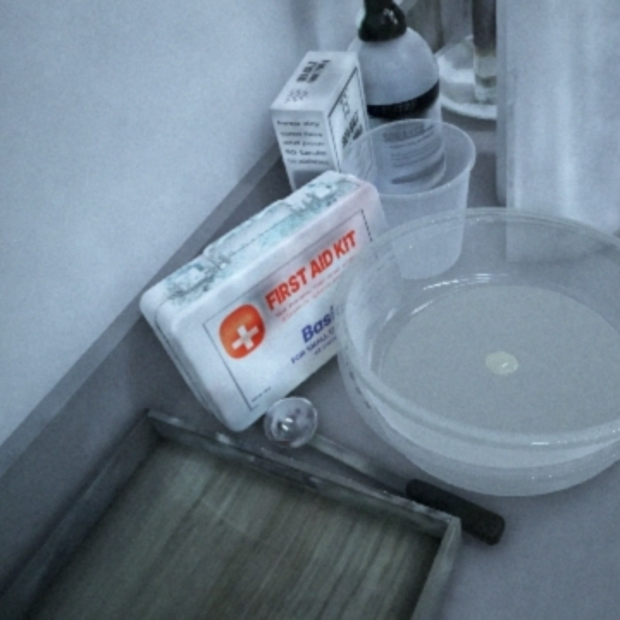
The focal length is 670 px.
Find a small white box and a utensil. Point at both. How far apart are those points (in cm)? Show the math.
Small white box: pixel (314, 93), depth ≈ 56.1 cm
Utensil: pixel (479, 522), depth ≈ 45.4 cm
Gap across the image ≈ 34.7 cm
Depth gap = 56.1 - 45.4 = 10.7 cm
Total distance = √(gap across the image² + depth gap²) = √(34.7² + 10.7²) = 36.3 cm
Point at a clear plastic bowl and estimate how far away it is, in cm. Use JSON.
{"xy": [464, 367], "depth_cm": 53.1}
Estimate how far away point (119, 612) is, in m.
0.452
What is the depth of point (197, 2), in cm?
51.9
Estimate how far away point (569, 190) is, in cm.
57.8
